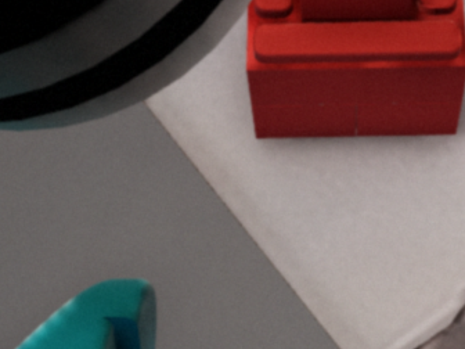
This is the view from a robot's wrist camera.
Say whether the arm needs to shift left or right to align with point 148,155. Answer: I'm going with left.
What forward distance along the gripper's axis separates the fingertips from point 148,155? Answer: 6.5 cm in the pointing direction.
